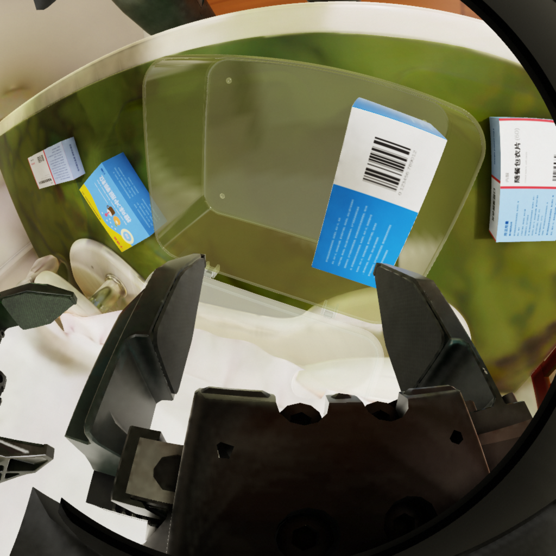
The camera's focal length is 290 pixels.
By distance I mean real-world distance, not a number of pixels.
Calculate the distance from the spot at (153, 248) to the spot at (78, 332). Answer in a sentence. The vector from the spot at (153, 248) to the spot at (78, 332) has a length of 183 mm.
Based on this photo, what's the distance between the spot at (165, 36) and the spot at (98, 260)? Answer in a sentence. From the spot at (165, 36) to the spot at (98, 260) it is 385 mm.
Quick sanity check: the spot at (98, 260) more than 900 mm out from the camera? No
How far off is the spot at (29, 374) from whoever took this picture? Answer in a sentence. The camera is separated from the spot at (29, 374) by 296 mm.
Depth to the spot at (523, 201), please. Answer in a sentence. The camera sees the spot at (523, 201) at a depth of 173 mm.
